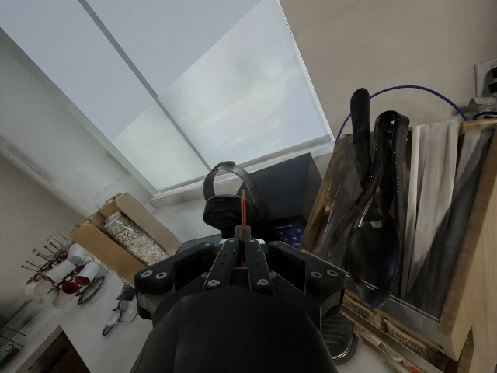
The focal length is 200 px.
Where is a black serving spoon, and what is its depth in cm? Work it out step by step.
Location: (374, 255)
Opposite edges: (373, 194), (373, 309)
Span in pixels = 309 - 194 = 115 px
Physical span ≈ 12.9 cm
Distance = focal length · physical span / span in pixels = 200 · 12.9 / 115 = 22.4 cm
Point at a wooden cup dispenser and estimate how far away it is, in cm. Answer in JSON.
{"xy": [99, 245], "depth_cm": 67.1}
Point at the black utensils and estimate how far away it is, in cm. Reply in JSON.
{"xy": [400, 200], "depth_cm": 22.0}
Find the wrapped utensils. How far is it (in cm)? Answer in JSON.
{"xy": [412, 297], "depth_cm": 20.3}
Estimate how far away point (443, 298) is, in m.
0.19
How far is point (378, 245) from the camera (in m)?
0.23
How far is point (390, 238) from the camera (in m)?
0.23
